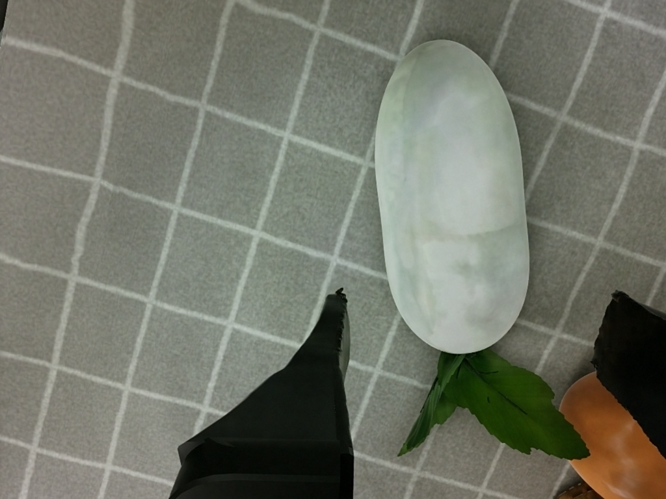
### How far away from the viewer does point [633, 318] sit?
By my estimate, point [633, 318] is 10.7 centimetres from the camera.

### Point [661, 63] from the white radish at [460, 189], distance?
Measured in 3D, the distance from point [661, 63] to the white radish at [460, 189] is 12.9 centimetres.

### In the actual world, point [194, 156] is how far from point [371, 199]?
The estimated distance from point [371, 199] to point [194, 156] is 8.4 centimetres.

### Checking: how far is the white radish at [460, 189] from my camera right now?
The white radish at [460, 189] has a depth from the camera of 14.1 centimetres.

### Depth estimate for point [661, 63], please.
In camera coordinates, point [661, 63] has a depth of 18.1 centimetres.

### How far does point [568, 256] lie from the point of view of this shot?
The distance from the camera to point [568, 256] is 19.0 centimetres.

